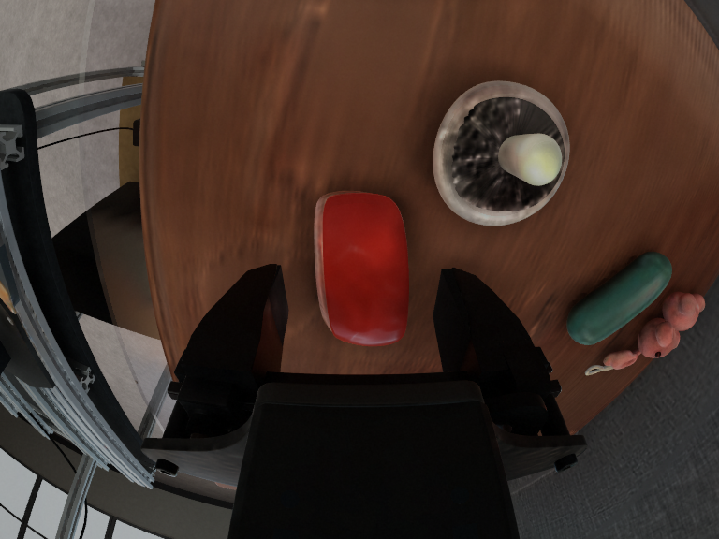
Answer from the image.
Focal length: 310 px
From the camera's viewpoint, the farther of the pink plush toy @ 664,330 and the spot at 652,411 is the spot at 652,411.
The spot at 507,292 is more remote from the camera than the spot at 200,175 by 35 mm.
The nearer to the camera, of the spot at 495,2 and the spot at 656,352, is the spot at 495,2.
